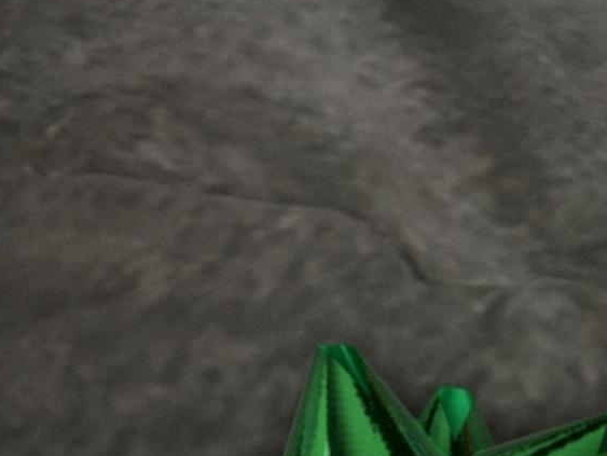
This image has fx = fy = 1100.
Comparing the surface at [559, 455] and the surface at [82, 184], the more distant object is the surface at [82, 184].
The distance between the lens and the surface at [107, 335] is 5.9 inches.
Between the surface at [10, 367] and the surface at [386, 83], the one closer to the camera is the surface at [10, 367].
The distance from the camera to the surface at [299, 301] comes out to 5.9 inches.
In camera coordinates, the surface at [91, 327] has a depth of 5.9 inches.
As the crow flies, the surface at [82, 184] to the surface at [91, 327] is 1.0 inches.
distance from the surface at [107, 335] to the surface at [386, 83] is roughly 2.3 inches
